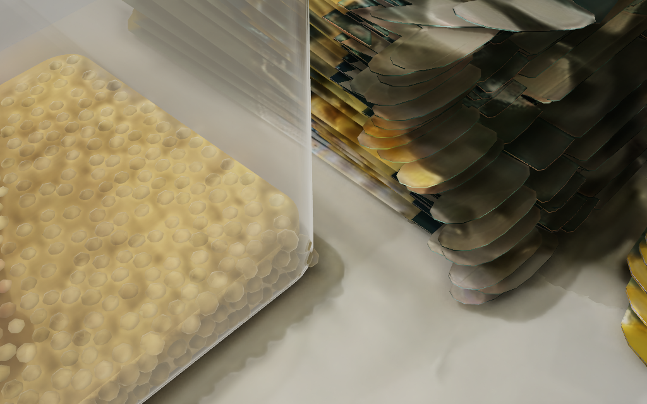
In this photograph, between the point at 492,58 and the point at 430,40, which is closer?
the point at 430,40

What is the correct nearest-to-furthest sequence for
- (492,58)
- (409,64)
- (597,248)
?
1. (409,64)
2. (492,58)
3. (597,248)

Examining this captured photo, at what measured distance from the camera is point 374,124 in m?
0.217

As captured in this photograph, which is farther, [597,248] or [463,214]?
[597,248]

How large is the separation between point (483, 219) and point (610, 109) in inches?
2.64

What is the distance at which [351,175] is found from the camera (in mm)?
278

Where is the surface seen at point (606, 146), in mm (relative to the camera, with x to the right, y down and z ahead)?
(97, -19, 256)

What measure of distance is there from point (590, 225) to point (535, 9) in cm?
9.6

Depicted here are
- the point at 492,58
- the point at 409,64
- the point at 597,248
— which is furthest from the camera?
the point at 597,248

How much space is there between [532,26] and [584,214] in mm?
86

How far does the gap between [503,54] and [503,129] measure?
0.94 inches

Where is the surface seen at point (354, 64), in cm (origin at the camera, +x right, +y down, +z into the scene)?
(1.0, -4.4, 23.8)

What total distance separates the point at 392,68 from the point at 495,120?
2.21 inches

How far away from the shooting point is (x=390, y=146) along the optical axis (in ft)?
0.724

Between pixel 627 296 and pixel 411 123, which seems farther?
pixel 627 296

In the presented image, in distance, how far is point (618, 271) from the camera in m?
0.252

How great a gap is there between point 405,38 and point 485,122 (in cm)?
4.8

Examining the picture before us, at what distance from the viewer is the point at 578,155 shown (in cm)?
24.8

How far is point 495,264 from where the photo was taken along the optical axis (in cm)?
24.0

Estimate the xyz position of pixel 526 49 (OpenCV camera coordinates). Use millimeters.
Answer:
(65, -49, 238)

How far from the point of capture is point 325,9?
236mm

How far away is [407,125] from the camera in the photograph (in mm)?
216

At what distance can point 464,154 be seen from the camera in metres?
0.229
